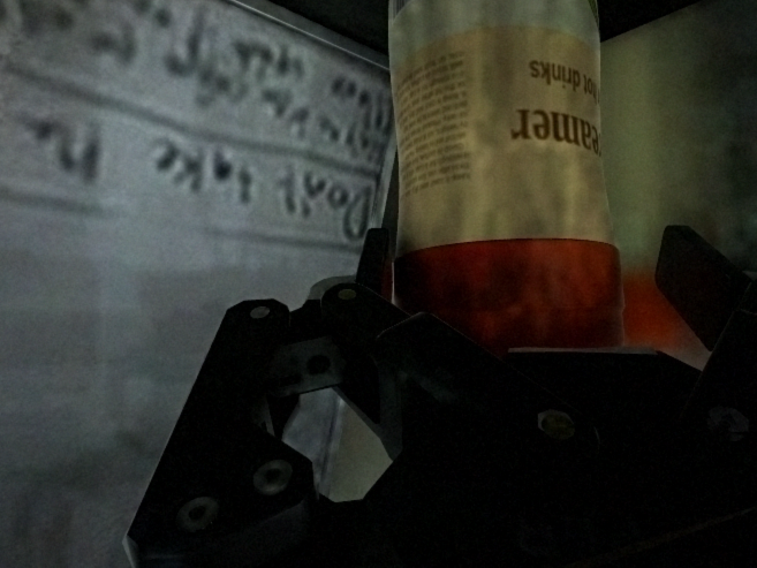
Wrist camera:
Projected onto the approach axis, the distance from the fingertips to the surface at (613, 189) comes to 3.0 centimeters.
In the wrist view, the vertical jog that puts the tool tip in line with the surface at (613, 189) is 0.7 centimeters up.
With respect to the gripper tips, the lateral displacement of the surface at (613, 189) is 4.2 centimeters to the right.
